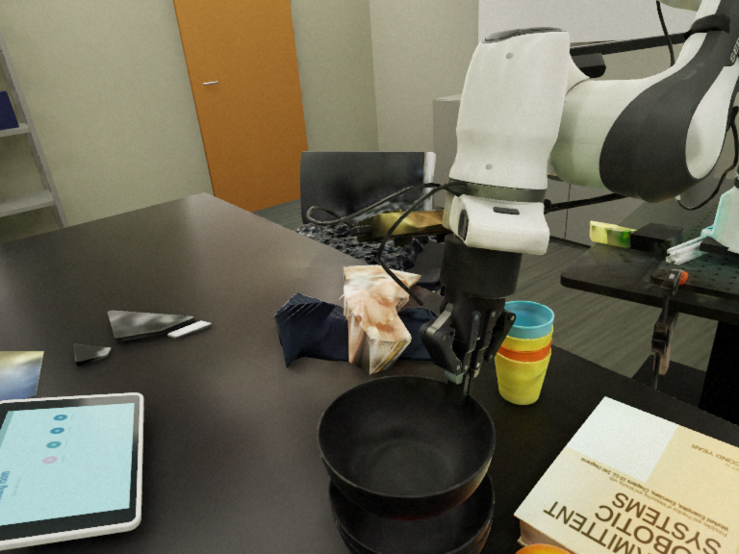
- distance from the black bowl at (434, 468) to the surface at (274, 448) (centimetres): 26.7
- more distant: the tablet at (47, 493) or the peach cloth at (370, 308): peach cloth
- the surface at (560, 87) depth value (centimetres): 42.4
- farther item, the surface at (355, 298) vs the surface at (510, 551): surface at (355, 298)
